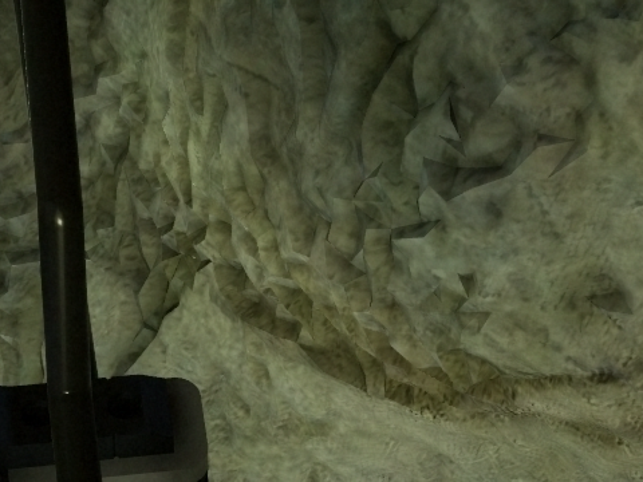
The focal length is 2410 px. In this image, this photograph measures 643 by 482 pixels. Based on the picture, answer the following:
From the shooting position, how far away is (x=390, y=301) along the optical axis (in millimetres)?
1004

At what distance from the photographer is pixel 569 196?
949mm

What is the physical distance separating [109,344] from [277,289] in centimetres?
12.4

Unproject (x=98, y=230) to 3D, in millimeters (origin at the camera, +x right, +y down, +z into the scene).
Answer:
(-107, -5, 1155)

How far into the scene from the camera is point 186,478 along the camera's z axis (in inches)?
17.74

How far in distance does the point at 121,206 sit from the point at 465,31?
0.244 m

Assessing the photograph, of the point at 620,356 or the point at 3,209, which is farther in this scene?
the point at 3,209

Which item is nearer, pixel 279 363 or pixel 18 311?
pixel 279 363

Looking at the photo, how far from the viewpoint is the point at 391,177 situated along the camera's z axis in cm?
98.5

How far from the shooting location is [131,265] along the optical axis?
115.0 centimetres

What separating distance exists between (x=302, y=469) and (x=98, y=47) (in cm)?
22.8

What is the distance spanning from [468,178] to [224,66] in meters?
0.151

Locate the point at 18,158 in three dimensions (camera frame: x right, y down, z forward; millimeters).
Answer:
(-146, -40, 1157)

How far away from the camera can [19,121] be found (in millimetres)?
1161

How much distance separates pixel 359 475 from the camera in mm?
1069

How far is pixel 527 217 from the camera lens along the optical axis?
955mm

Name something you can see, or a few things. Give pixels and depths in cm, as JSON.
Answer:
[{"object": "black clothes hanger", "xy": [71, 458], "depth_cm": 37.8}]
